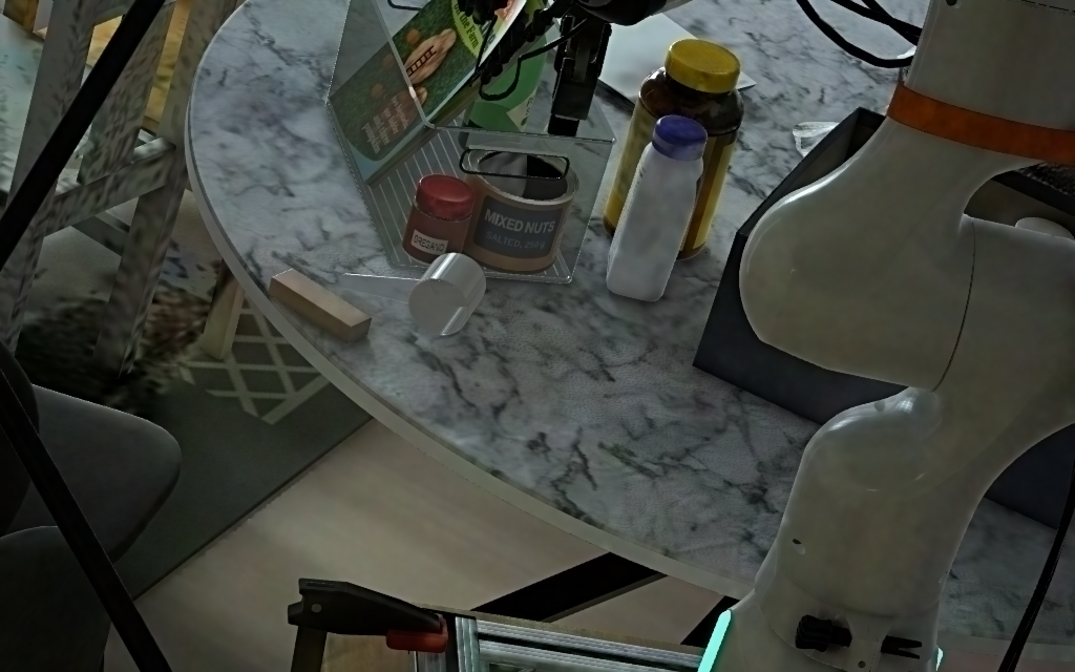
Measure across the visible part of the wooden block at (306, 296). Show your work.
Real size ≈ 8.0 cm
Edge pixels: (273, 276), (365, 334)
Size in the image = sqrt((365 - 273)^2 + (334 - 276)^2) = 109 px
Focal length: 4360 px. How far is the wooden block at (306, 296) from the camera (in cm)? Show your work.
Distance = focal length * real size / size in the image = 4360 * 8.0 / 109 = 320.0 cm
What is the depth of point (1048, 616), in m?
3.04
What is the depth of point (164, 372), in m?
4.43
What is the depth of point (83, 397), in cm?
435.5
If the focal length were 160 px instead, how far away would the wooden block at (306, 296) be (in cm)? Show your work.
Distance = focal length * real size / size in the image = 160 * 8.0 / 109 = 11.7 cm
